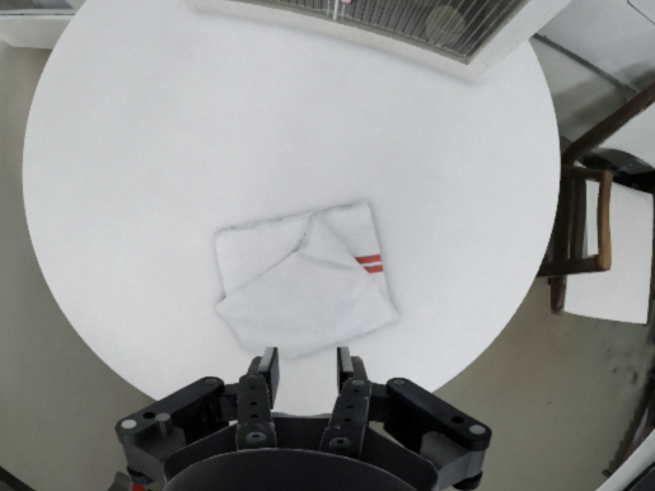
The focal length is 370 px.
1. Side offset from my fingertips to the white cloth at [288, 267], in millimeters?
left 41 millimeters
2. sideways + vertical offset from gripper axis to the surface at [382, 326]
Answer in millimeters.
right 89 millimeters, down 83 millimeters
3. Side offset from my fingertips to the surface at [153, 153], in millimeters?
left 244 millimeters
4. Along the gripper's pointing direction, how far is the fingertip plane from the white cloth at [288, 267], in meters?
0.287 meters
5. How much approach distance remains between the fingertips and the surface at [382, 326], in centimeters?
29.9 centimeters
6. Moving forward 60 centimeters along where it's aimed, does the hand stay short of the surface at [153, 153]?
nope
